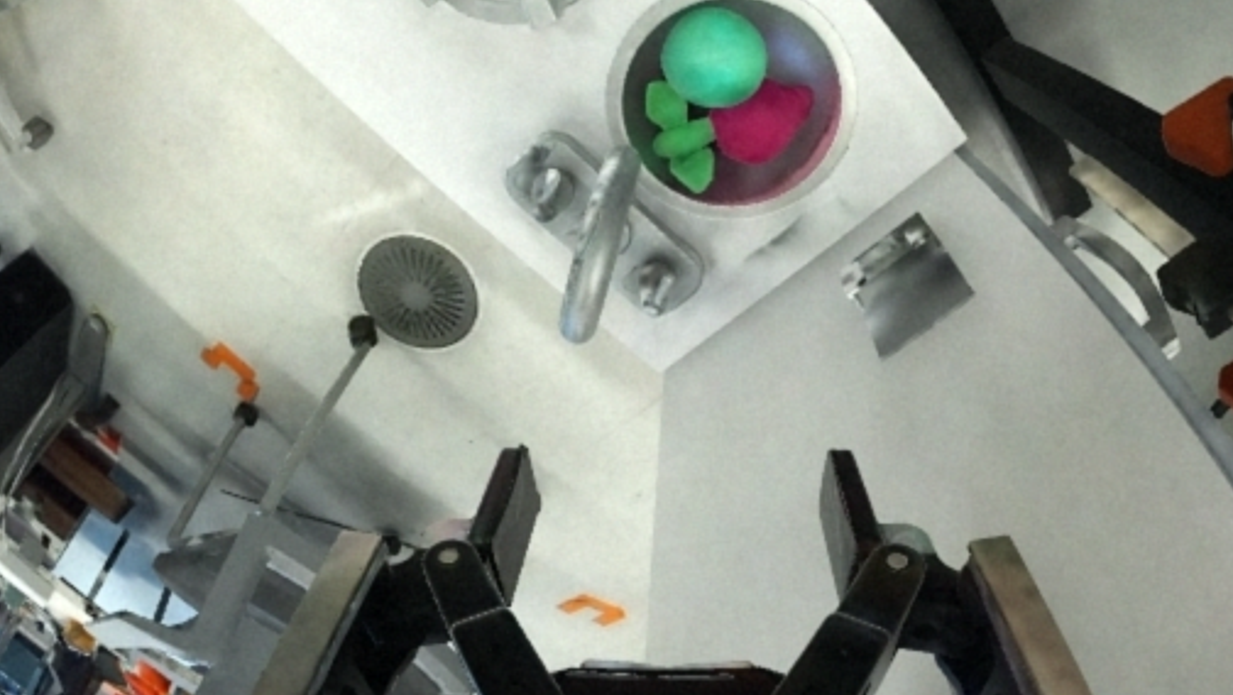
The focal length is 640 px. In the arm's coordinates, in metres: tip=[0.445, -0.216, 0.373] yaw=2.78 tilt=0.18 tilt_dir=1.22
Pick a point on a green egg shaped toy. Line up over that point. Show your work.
Green egg shaped toy: at (710, 74)
Spot straight below the gripper: (686, 118)
Offset right in the picture ≈ 0.015 m
Offset up in the picture ≈ 0.042 m
Picture right, in the arm's axes = (cos(yaw), sin(yaw)) = (cos(2.78), sin(2.78)) = (-0.935, 0.354)
Picture up, in the arm's axes = (-sin(yaw), cos(yaw)) = (-0.354, -0.935)
Move = offset right * picture right + offset up * picture up = 0.015 * (-0.935, 0.354) + 0.042 * (-0.354, -0.935) = (-0.029, -0.034) m
Target = tip + move = (0.445, -0.216) + (-0.029, -0.034) = (0.416, -0.250) m
Distance to move = sqrt((-0.029)^2 + (-0.034)^2) = 0.045 m
Lined up already (within 0.02 m)? 0.045 >= 0.02, so no
